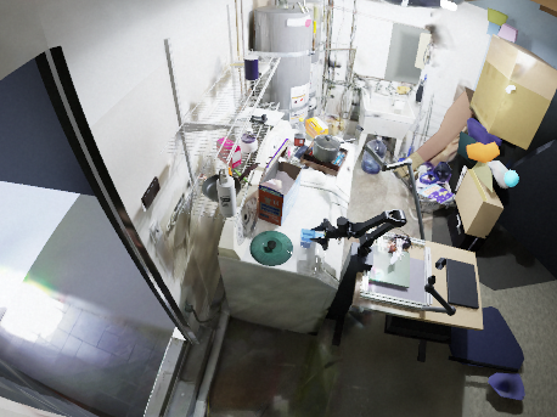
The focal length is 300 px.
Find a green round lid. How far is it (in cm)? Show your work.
Pixel: (276, 243)
Edge pixels: (249, 248), (293, 248)
Size in the image = 293 − 249 = 44 px
Real size ≈ 24.5 cm
Depth = focal length × real size ÷ size in the image = 300 × 24.5 ÷ 44 = 167.0 cm
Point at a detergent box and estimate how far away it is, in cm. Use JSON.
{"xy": [276, 186], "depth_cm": 163.8}
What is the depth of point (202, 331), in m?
2.17
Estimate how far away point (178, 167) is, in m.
1.45
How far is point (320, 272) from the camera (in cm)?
161.4
